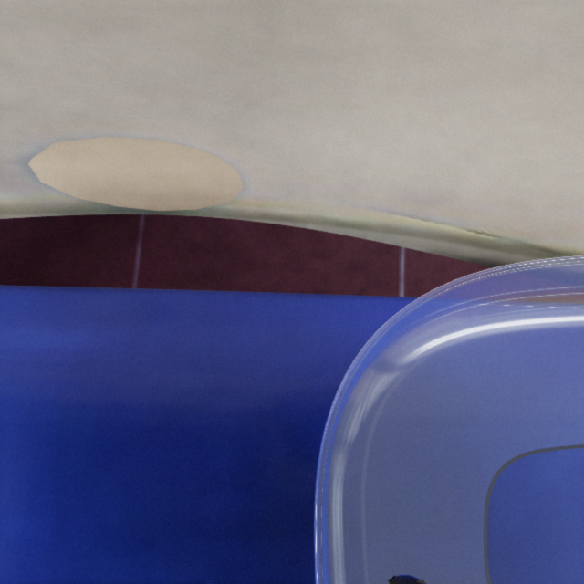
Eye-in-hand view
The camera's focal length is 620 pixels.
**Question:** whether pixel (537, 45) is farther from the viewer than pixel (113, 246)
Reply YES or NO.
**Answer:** NO.

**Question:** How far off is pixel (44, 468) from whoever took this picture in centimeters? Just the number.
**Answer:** 12.0

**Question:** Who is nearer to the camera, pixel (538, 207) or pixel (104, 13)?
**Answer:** pixel (104, 13)

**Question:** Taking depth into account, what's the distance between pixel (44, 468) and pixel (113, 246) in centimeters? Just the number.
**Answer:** 86.2

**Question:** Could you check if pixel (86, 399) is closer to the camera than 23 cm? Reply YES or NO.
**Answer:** YES.

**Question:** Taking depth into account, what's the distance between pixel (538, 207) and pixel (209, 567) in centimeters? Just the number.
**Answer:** 9.2

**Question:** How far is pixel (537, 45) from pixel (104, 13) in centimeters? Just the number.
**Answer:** 4.8

